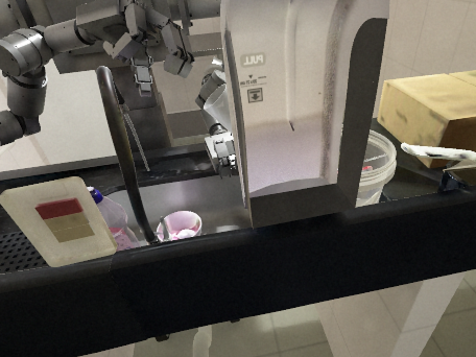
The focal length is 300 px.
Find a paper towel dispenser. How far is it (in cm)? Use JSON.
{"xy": [281, 183], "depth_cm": 49.2}
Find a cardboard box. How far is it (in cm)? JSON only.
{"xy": [439, 102], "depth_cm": 76.9}
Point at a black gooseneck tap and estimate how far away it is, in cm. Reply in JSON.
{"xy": [115, 109], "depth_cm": 42.4}
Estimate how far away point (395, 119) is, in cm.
90.4
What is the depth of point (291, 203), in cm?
43.0
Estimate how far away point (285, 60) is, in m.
0.383
